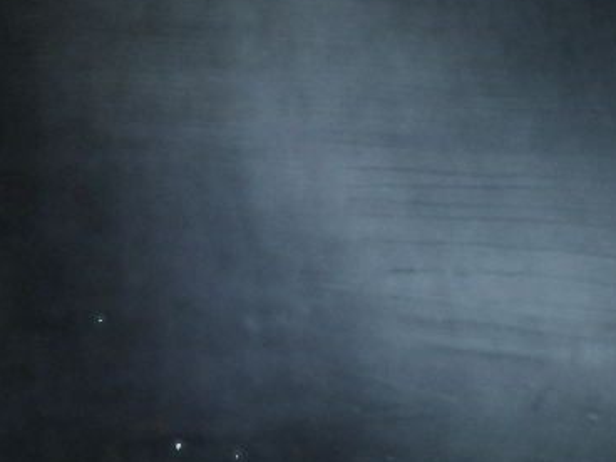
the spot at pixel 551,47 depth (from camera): 25.6 cm
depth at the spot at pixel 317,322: 20.6 cm
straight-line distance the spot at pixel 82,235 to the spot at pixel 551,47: 17.9 cm
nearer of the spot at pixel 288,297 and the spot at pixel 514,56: the spot at pixel 288,297
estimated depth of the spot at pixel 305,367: 20.1 cm
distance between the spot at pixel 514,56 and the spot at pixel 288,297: 12.3 cm
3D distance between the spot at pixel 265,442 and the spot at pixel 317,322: 3.9 cm
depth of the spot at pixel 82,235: 20.5 cm
